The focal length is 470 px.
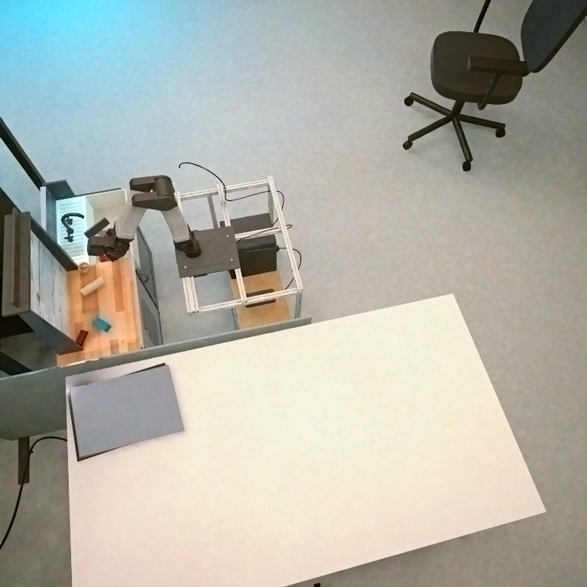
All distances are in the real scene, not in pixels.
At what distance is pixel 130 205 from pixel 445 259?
1.687m

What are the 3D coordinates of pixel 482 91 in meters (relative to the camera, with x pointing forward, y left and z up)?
(2.365, -0.953, 1.018)

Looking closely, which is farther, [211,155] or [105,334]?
[211,155]

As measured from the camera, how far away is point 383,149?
2.812m

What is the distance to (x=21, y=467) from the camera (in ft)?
6.472

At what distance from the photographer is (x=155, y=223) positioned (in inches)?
100.10

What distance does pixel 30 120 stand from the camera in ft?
9.328

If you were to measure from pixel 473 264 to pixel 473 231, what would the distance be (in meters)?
0.205

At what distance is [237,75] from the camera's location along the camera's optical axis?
3.057 metres

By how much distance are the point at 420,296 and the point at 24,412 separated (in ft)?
5.967

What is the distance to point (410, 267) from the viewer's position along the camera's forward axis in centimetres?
246.1

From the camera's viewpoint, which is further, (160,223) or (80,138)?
(80,138)

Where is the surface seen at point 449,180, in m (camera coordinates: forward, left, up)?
(2.721, -0.901, 0.653)

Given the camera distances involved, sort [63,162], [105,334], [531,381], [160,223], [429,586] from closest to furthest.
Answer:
[105,334]
[429,586]
[531,381]
[160,223]
[63,162]

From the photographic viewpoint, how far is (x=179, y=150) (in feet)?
9.081

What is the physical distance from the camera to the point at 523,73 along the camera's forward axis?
2132 mm

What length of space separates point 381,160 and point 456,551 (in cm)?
202.9
